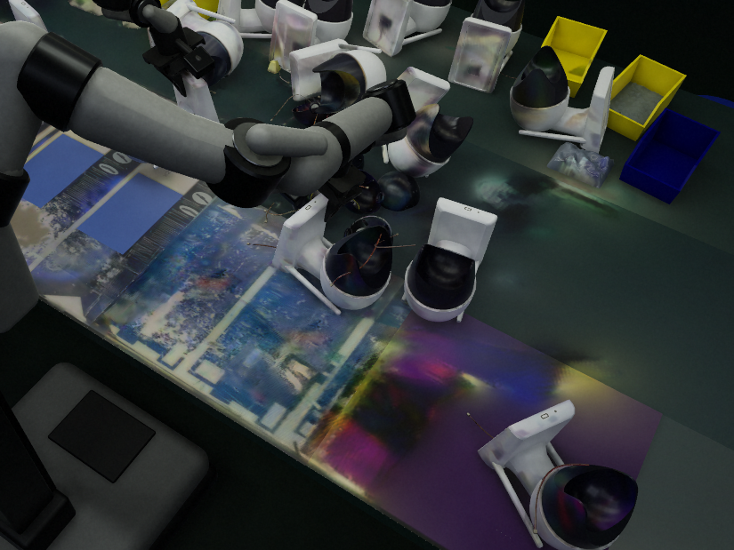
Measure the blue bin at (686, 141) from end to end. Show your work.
True size ≈ 18.0 cm
Endpoints: (642, 190), (692, 119)
Size in pixels = sqrt((692 - 642)^2 + (190 - 119)^2) = 87 px
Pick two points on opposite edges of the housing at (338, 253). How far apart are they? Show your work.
True size ≈ 19.6 cm
Endpoints: (290, 216), (385, 289)
Size in pixels = sqrt((385 - 290)^2 + (289 - 216)^2) = 120 px
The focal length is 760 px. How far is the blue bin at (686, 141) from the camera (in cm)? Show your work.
Distance from the camera = focal length * true size / size in pixels = 760 * 18.0 / 87 = 157.2 cm
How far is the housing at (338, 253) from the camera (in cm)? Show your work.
Distance from the camera = focal length * true size / size in pixels = 760 * 19.6 / 120 = 124.1 cm
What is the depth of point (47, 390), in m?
1.81
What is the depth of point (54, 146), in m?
1.54
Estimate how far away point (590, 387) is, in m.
1.22
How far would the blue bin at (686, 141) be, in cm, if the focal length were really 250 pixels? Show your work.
Distance from the camera = focal length * true size / size in pixels = 250 * 18.0 / 87 = 51.7 cm
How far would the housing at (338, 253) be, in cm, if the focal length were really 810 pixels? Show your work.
Distance from the camera = focal length * true size / size in pixels = 810 * 19.6 / 120 = 132.3 cm
